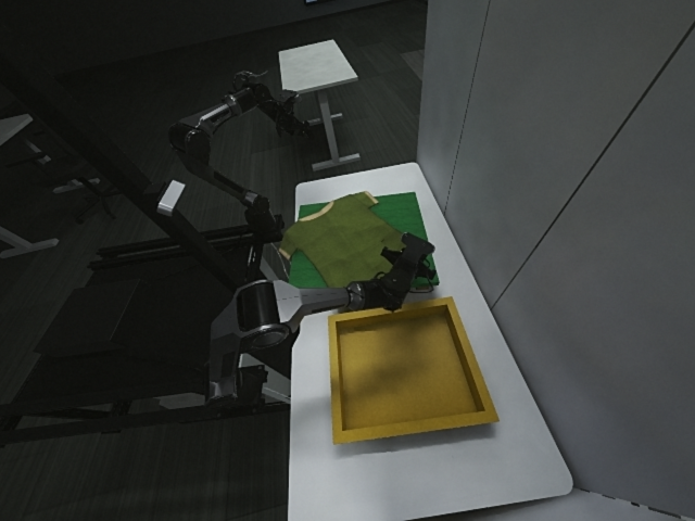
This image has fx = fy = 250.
What's the distance to the open container at column 429, row 357 from the camera position, in cm?
The camera is 67.5 centimetres from the open container at column 429, row 357.

So how far away from us is point column 400, row 516 in this picture, in cm?
The camera is 51.2 centimetres from point column 400, row 516.

How far from the camera would you say point column 583, row 414 is, in cm?
45.0 centimetres from the camera.

For this image, determine the depth of point column 498, row 24. Give it in cm.
It's 48.0 centimetres away.

How far is point column 317, row 376 from me, looking through this camera, in cm?
I'd estimate 70.2 centimetres.

Give the depth of point column 71, row 507 relative to the camera. Give it in cm.
It's about 125.7 centimetres away.

Please tell me the depth of point column 349, row 77 as seen from the camera. Give it in cm.
Close to 198.6 centimetres.

What distance separates point column 191, row 154 from the camera, in cm?
Estimated at 66.5 centimetres.

